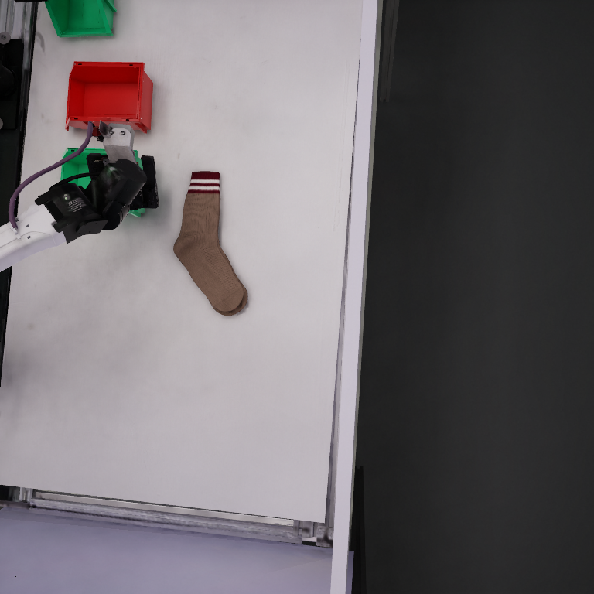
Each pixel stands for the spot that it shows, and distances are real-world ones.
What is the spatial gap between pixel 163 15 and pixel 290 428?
899 millimetres

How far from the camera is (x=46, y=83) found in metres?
1.209

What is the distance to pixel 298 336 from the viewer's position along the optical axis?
1.113m

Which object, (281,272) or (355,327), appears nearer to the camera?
(355,327)

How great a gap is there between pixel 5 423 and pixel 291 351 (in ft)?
2.044

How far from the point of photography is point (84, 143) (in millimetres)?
913

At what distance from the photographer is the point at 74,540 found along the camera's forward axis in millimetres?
1078

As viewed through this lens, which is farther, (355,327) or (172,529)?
(172,529)

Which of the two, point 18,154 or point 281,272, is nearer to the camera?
point 281,272

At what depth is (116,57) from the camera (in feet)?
3.916

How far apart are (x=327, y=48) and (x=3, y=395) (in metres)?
0.986

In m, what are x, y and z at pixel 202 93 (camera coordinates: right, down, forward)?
(-0.197, -0.424, 1.167)

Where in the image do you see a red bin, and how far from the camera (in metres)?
[133,90], 1.181 metres

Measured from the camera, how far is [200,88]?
3.831 feet

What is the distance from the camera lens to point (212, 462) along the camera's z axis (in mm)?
1119

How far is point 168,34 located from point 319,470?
3.119 feet

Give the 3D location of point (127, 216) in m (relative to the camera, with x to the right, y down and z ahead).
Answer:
(-0.354, -0.167, 1.170)

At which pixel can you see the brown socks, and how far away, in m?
(209, 267), 1.124 m

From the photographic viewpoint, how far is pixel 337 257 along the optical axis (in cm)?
111.4
